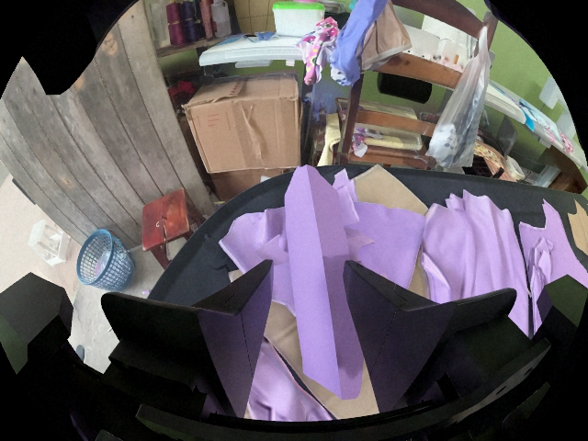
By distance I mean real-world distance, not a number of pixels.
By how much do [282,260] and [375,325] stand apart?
101 mm

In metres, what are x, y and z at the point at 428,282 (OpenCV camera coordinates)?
(0.115, 0.053, 0.158)

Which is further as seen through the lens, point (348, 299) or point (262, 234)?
point (262, 234)

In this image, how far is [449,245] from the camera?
0.168 meters

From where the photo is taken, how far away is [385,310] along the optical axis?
6.3cm

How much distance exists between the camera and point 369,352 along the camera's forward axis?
0.231 feet

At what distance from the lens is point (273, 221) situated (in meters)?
0.184

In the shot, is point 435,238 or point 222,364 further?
point 435,238

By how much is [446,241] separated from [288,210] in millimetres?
149

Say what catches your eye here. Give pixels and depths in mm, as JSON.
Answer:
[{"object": "blue waste basket", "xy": [121, 288], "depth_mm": 764}, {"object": "small red stool", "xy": [163, 226], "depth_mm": 712}]

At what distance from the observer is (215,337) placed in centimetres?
4.1

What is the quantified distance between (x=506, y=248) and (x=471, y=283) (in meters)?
0.083

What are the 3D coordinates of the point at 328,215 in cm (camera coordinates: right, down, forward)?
(2.4, -0.4, 15.1)

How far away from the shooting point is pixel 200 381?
1.46 inches

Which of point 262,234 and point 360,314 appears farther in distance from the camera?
point 262,234

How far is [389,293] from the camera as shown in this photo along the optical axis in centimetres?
6.7

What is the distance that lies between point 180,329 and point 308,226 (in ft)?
0.373

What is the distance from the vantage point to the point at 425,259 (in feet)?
0.525
